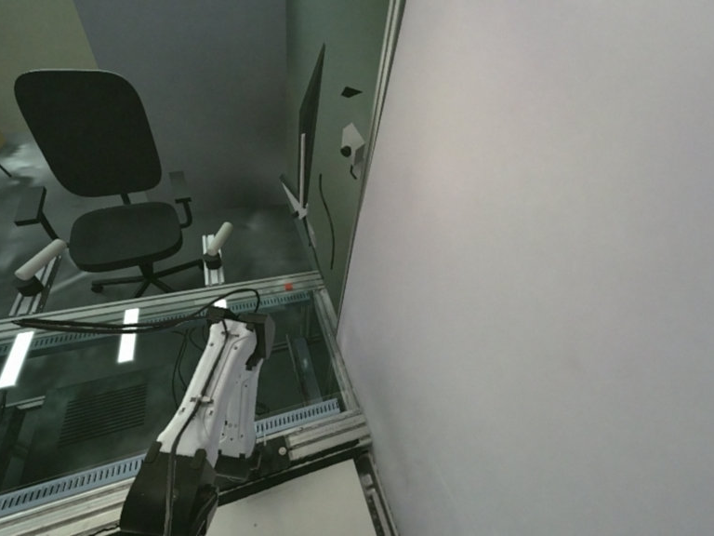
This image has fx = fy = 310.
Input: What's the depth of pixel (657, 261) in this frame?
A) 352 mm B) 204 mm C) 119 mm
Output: B
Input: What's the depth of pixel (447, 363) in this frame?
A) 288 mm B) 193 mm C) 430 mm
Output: C
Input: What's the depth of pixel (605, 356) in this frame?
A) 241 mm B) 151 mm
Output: A
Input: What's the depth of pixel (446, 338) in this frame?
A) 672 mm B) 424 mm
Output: B
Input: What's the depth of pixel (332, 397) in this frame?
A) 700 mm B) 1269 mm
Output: B
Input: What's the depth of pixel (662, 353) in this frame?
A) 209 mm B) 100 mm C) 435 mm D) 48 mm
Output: A
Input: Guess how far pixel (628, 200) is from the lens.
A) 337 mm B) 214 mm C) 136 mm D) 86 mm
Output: B
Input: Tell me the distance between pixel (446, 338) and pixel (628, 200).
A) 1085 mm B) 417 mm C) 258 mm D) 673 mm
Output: C
